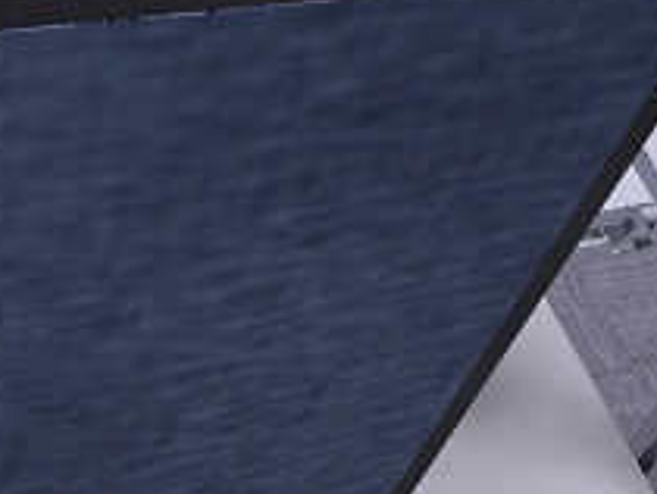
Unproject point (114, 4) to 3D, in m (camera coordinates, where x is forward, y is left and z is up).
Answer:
(0.322, 0.043, 0.048)

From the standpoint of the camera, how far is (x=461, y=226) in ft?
1.469

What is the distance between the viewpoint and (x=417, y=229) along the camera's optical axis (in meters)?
0.440

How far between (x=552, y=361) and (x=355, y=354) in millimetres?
623

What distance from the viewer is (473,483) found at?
1015 mm

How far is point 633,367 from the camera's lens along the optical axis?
1.368 meters

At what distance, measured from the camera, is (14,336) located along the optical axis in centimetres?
40.7

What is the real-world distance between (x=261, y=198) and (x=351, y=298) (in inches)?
2.70

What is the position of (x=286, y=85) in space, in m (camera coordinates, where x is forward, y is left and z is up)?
(0.365, 0.010, 0.036)

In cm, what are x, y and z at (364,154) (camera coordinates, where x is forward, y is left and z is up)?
(40.0, -0.9, 2.3)

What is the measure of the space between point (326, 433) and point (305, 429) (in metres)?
0.011

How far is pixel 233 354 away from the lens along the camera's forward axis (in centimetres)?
45.8

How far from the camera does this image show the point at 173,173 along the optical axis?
0.376m

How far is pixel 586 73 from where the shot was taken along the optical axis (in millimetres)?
409

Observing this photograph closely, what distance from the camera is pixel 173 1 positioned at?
32.9cm
